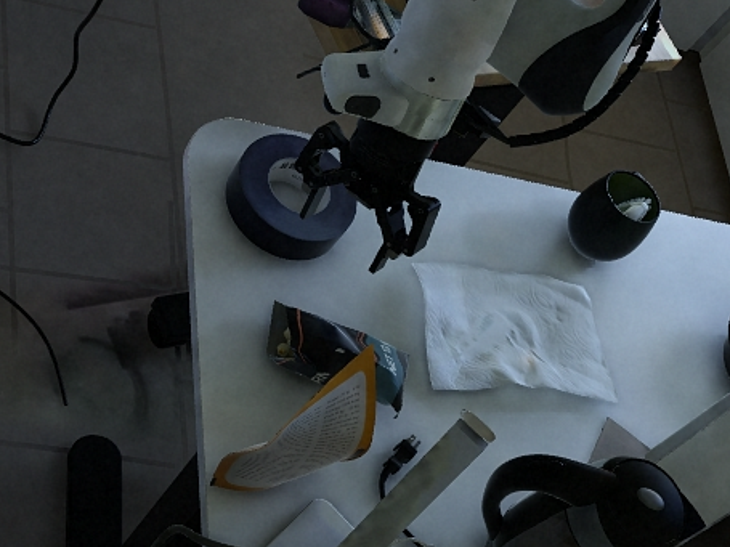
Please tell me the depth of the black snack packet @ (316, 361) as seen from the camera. The camera is 5.4 feet from the black snack packet @ (316, 361).
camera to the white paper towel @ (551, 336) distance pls Depth: 6.2 feet.
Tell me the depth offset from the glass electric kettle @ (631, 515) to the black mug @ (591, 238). It's 1.4 feet farther away.
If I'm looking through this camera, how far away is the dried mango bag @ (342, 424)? About 4.9 feet from the camera.
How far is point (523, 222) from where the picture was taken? Its depth is about 6.5 feet.
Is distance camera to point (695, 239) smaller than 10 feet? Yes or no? yes
